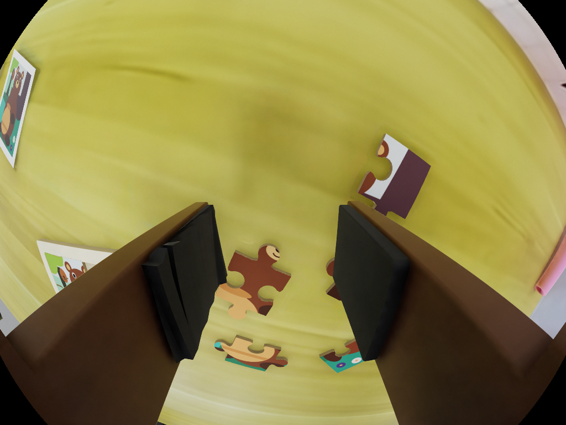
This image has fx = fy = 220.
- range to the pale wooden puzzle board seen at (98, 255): 9.5 cm.
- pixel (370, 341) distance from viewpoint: 3.5 cm.
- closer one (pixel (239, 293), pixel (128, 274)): Pixel (128, 274).
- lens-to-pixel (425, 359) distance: 2.1 cm.
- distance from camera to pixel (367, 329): 3.7 cm.
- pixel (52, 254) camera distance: 9.6 cm.
